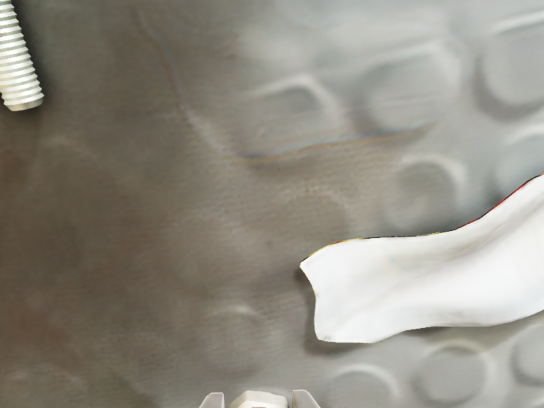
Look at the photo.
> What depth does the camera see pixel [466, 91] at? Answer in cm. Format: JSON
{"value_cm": 11.9}
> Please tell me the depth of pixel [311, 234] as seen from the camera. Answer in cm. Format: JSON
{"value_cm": 13.1}
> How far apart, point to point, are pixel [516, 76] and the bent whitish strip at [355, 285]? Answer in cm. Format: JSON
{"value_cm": 6.5}
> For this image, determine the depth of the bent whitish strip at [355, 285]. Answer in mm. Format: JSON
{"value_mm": 136}
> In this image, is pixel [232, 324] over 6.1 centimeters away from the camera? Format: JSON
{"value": true}
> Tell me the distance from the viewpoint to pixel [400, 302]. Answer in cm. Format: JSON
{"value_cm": 13.7}
